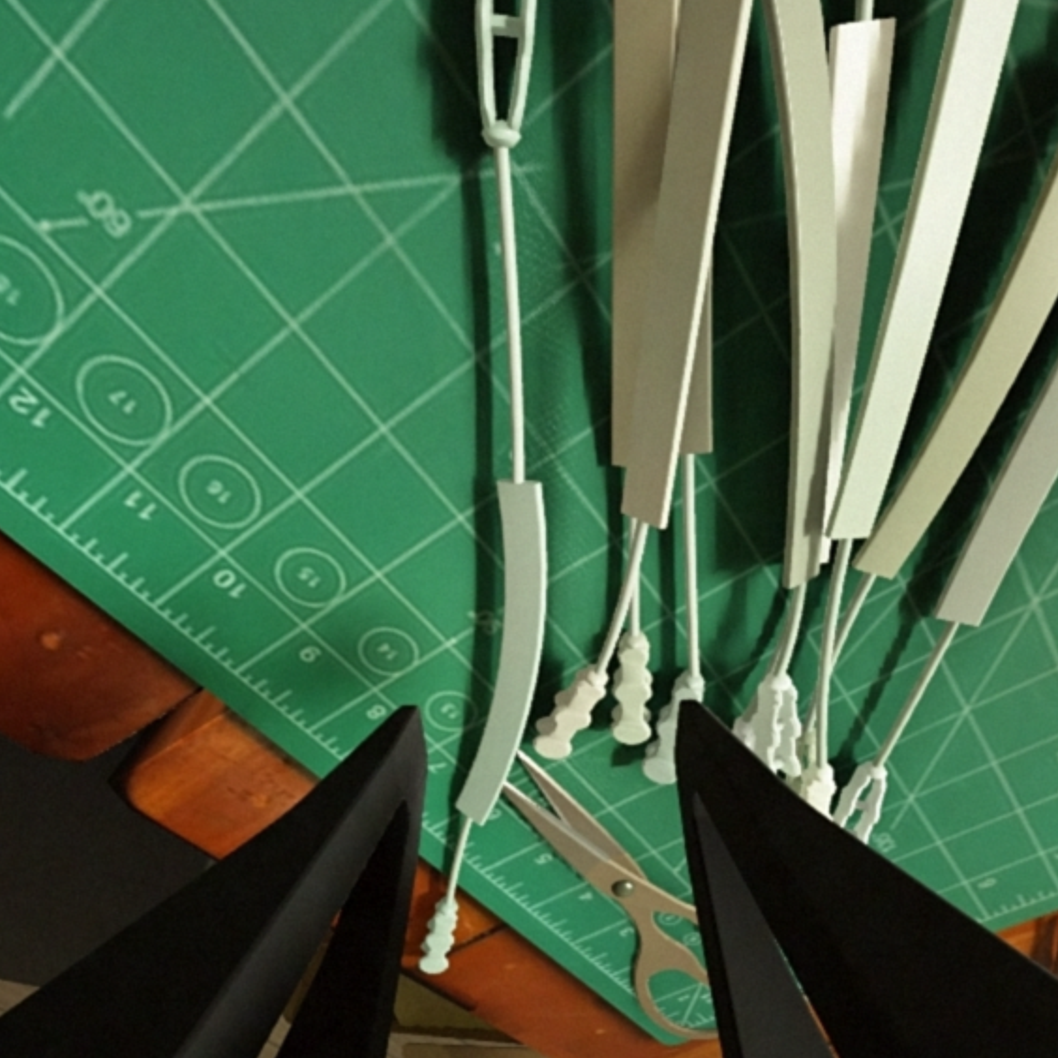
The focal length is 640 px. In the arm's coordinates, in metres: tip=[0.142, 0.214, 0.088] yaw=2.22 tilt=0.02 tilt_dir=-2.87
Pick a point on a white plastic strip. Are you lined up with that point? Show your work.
White plastic strip: at (479, 788)
Where the gripper would land: (548, 576)
Error right in the picture: about -0.021 m
Error up in the picture: about -0.066 m
Picture right, in the arm's axes = (cos(yaw), sin(yaw)) = (cos(2.22), sin(2.22)) = (-0.605, 0.797)
Picture up, in the arm's axes = (-sin(yaw), cos(yaw)) = (-0.797, -0.605)
Move = error right * picture right + error up * picture up = -0.021 * (-0.605, 0.797) + (-0.066) * (-0.797, -0.605) = (0.065, 0.023) m
New position = tip + move = (0.142, 0.214) + (0.065, 0.023) = (0.207, 0.237) m
Length of the move = sqrt(0.065^2 + 0.023^2) = 0.069 m
Lined up (within 0.02 m)? 0.069 >= 0.02, so no
